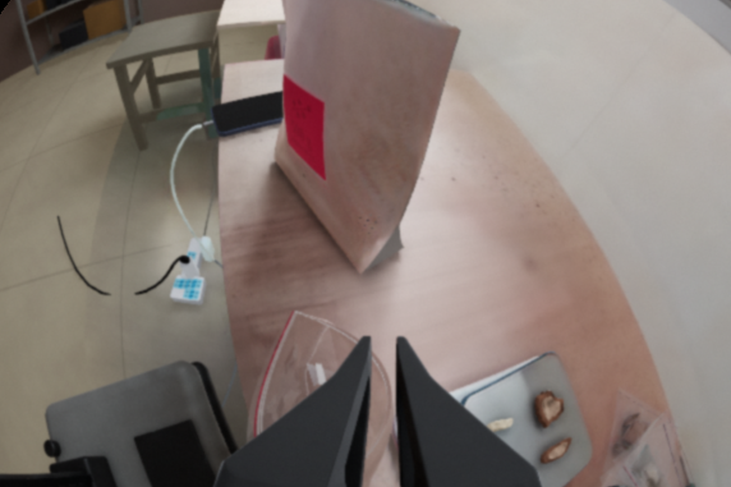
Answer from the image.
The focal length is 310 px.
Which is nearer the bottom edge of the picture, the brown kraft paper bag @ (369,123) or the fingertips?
the fingertips
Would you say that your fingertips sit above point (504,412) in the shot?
yes
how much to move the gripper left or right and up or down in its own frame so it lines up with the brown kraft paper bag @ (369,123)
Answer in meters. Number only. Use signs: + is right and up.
-0.010, 0.074
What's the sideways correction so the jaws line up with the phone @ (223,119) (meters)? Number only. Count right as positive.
-0.216
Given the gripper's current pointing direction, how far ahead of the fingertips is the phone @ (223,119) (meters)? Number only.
0.304
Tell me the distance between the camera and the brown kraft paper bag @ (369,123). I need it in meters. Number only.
0.173
